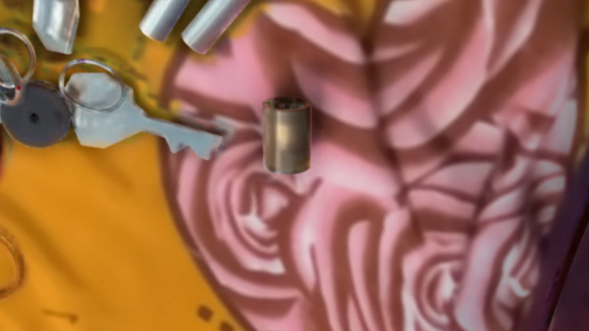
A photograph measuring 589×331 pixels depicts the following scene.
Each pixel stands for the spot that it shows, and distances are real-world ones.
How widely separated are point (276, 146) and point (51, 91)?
2.72 inches

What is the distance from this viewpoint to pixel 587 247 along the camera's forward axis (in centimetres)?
15.3

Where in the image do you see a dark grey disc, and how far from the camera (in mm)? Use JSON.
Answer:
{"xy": [37, 112], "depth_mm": 189}

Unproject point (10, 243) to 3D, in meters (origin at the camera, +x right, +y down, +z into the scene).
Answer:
(-0.095, 0.026, 0.210)

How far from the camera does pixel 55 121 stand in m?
0.191

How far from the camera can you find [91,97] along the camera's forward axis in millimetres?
191

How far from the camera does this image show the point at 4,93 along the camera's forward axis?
18.9cm

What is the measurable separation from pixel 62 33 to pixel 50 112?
2.5 centimetres

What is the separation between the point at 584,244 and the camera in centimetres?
15.4

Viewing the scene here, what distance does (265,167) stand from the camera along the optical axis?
7.65 inches

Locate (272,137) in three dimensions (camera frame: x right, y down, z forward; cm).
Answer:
(-0.7, -0.8, 18.8)

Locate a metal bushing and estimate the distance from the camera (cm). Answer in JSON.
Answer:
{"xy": [278, 133], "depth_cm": 18.7}

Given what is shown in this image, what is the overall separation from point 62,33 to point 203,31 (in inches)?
1.60

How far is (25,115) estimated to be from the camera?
18.9 cm

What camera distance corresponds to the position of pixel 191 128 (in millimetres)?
198
